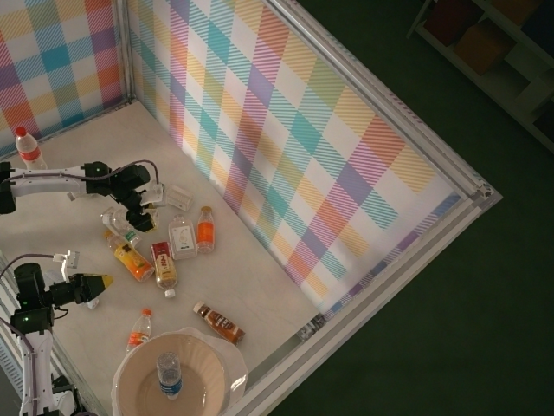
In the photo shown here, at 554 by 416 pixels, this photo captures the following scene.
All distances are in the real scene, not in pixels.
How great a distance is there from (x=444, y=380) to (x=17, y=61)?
2.33m

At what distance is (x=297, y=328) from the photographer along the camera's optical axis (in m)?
1.59

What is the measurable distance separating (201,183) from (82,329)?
0.65 meters

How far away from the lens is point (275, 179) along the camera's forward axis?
1.40 m

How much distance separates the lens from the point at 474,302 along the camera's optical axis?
264.5cm

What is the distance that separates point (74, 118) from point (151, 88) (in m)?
0.34

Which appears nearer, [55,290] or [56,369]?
[55,290]

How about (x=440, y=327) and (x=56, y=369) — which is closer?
(x=56, y=369)

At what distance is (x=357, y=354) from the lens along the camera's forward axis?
2370 millimetres

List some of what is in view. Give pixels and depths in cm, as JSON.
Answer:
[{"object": "clear tea bottle", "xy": [175, 193], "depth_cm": 167.3}, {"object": "brown drink bottle", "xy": [228, 326], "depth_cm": 149.1}, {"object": "plastic bottle", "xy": [165, 373], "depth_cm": 129.5}]

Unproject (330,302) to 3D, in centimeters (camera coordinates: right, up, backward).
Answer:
(17.5, -31.1, -154.1)

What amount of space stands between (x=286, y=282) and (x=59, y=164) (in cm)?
92.2

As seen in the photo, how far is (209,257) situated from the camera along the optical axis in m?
1.65

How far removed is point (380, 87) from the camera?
2.893 feet

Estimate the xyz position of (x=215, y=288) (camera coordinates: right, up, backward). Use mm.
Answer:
(-208, -273, -1599)

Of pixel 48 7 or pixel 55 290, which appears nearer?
pixel 55 290

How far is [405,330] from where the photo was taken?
2.48 metres

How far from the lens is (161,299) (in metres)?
1.54
